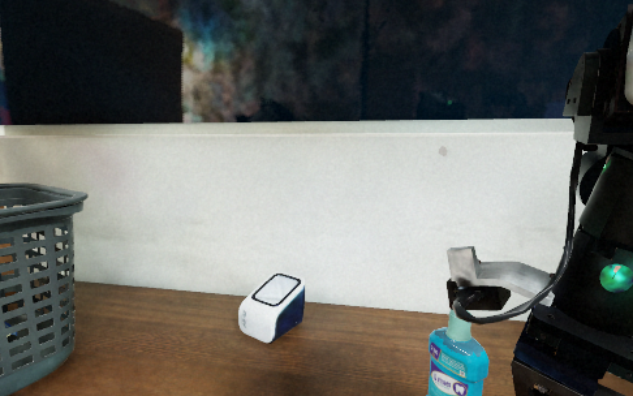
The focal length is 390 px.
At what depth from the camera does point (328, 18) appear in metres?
0.777

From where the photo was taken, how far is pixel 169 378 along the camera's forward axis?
59.8 centimetres

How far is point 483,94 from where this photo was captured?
745mm

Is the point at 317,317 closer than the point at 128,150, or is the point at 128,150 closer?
the point at 317,317

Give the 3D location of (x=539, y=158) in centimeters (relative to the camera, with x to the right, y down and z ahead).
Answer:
(39.9, -7.0, 71.0)

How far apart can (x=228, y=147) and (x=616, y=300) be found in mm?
715

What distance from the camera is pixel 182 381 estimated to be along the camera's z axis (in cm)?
59.2

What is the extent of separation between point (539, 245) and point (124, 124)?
0.908m

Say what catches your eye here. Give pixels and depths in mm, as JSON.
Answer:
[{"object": "blue mouthwash bottle", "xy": [464, 382], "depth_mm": 441}, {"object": "grey plastic basket", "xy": [13, 366], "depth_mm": 585}]

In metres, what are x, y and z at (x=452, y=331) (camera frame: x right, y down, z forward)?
(0.158, 0.156, 0.452)

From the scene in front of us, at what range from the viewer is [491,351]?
66.7cm

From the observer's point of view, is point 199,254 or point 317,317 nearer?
point 317,317

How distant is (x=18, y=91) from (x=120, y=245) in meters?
0.443

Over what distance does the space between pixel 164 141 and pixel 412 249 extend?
57.1 cm

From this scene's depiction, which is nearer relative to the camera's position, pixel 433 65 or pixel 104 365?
pixel 104 365

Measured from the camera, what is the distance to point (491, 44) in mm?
728

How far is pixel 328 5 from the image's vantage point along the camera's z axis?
773 mm

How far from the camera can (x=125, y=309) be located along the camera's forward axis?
0.827 m
